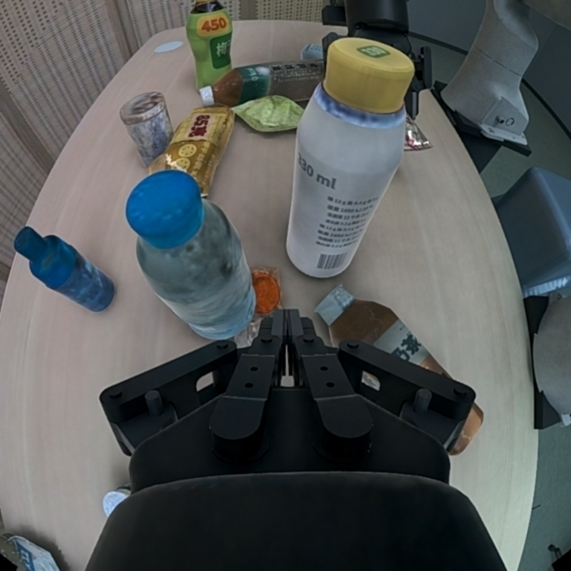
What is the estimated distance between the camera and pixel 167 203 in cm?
10.6

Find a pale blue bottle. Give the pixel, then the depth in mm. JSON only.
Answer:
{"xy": [184, 282], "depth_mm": 132}

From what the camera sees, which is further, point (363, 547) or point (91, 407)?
point (91, 407)

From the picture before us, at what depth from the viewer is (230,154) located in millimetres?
328

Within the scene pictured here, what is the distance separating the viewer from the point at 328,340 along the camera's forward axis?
25.0cm

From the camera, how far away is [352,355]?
10.3 centimetres

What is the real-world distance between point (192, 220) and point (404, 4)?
338 mm

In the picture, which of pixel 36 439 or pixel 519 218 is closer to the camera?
pixel 36 439

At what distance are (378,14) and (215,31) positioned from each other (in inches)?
8.85

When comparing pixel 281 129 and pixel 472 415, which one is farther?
pixel 281 129

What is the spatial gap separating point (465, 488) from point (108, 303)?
41.9cm

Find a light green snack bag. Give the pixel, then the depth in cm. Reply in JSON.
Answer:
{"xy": [268, 120], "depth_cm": 31.8}

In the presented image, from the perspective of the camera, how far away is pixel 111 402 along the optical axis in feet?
0.23

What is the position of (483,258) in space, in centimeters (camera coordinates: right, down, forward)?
(25.1, -3.4, 29.1)

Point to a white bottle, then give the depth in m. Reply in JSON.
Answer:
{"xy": [323, 203], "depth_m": 0.165}

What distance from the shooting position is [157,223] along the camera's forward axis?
0.10 metres

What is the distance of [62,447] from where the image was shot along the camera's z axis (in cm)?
19.2

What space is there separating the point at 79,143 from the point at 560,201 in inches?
33.93

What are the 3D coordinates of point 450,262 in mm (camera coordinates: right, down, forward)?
(193, -26, 286)

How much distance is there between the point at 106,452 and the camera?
19.8 cm
